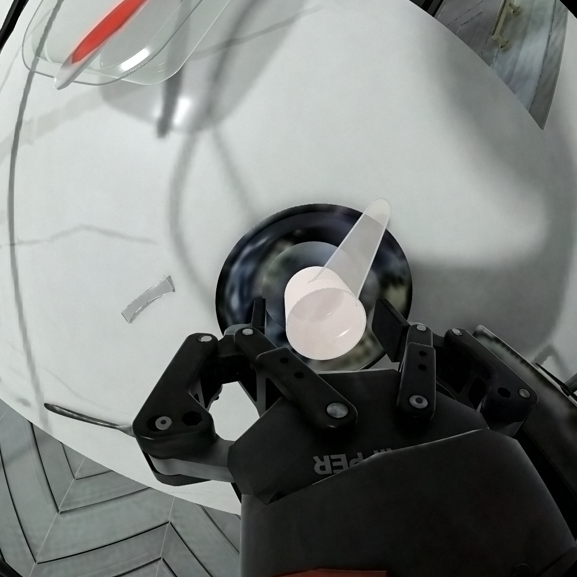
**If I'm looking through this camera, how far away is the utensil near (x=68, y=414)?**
9.6 in

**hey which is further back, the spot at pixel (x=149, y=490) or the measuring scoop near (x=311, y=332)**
the spot at pixel (x=149, y=490)

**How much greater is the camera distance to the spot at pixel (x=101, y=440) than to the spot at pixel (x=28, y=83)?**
5.9 in

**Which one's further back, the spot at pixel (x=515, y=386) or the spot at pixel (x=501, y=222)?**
the spot at pixel (x=501, y=222)

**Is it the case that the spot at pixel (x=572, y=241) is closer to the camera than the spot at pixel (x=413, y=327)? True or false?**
false

